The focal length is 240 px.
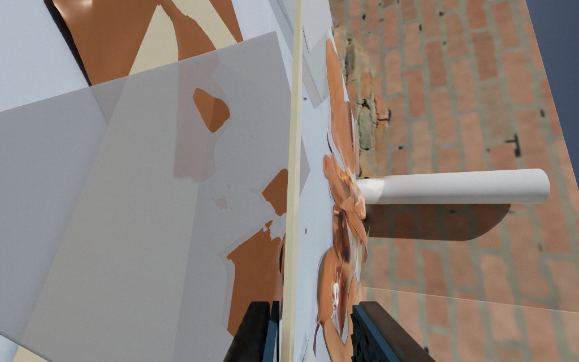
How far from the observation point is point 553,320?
0.637m

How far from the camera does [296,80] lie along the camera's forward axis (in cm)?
7.5

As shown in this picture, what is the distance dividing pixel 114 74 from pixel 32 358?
9.5 centimetres

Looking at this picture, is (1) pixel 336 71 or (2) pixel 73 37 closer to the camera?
(2) pixel 73 37

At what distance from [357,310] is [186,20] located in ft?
0.489

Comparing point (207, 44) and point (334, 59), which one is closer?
point (207, 44)

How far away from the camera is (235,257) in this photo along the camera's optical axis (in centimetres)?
14.3

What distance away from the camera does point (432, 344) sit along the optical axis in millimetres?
718

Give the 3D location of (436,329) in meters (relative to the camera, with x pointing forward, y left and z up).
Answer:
(0.725, -0.450, -0.455)

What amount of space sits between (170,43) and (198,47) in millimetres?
18

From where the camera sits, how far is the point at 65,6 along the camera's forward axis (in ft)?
0.256

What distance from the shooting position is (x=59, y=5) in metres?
0.077

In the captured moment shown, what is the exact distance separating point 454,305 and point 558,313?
0.238 meters

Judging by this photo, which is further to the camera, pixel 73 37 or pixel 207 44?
pixel 207 44

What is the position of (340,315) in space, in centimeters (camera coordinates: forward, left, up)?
(44.6, -9.6, -25.4)

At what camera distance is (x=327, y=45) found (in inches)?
17.46

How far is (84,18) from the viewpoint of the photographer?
8.1 cm
